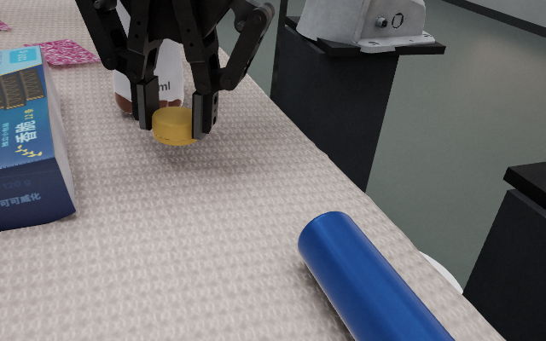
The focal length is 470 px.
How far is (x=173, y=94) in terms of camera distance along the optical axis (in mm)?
426

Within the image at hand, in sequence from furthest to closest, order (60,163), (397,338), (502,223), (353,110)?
(353,110) → (502,223) → (60,163) → (397,338)

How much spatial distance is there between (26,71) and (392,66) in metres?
0.534

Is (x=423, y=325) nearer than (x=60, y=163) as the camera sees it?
Yes

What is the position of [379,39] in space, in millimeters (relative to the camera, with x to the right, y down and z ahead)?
(160, -197, 712)

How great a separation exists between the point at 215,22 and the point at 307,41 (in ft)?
1.452

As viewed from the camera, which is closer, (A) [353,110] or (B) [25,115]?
(B) [25,115]

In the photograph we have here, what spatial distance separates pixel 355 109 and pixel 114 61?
492mm

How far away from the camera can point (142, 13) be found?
0.302m

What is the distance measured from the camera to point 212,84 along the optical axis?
0.325m

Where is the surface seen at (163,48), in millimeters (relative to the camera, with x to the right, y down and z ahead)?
(-93, -104, 401)

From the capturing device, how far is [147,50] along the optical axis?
323 mm

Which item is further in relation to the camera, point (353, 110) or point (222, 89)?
point (353, 110)

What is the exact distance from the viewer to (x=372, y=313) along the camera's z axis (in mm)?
220

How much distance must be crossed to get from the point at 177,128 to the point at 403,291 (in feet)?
0.650

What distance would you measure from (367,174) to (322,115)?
0.550ft

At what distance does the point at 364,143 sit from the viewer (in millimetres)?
804

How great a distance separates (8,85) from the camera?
0.359m

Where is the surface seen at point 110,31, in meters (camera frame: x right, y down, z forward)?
(-0.113, -0.097, 0.327)

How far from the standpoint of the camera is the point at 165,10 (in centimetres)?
30.5

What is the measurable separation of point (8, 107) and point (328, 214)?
234mm

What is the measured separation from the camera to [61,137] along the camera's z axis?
14.06 inches

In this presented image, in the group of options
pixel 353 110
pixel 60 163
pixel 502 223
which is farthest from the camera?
pixel 353 110
